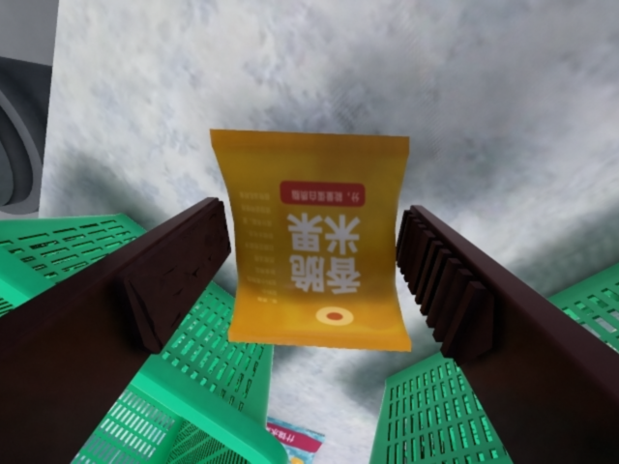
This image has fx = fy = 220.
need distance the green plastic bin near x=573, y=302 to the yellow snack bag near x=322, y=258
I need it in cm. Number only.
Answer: 17.8
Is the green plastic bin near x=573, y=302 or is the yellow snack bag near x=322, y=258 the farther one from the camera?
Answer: green plastic bin
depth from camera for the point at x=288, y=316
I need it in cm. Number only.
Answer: 7.8
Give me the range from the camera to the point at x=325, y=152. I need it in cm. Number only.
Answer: 6.9
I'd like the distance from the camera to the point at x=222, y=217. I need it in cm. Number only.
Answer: 7.8
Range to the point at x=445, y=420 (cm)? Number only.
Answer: 13.9
